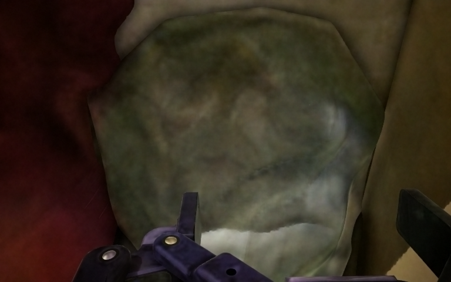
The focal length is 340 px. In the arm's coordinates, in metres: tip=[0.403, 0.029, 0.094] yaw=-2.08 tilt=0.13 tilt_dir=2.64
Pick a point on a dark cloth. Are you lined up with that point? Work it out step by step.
Dark cloth: at (357, 228)
Where the gripper would land: (276, 151)
Gap right in the image ≈ 0.078 m
Gap up in the image ≈ -0.090 m
Image right, in the arm's axes = (cos(yaw), sin(yaw)) = (cos(-2.08), sin(-2.08)) = (-0.487, -0.873)
Image up, in the arm's axes = (-sin(yaw), cos(yaw)) = (0.873, -0.487)
Move = gap right × image right + gap up × image up = 0.078 × (-0.487, -0.873) + (-0.090) × (0.873, -0.487) = (-0.117, -0.024) m
New position = tip + move = (0.403, 0.029) + (-0.117, -0.024) = (0.286, 0.005) m
Length of the move = √((-0.117)² + (-0.024)²) = 0.119 m
Lined up (within 0.02 m)? 0.119 ≥ 0.02, so no
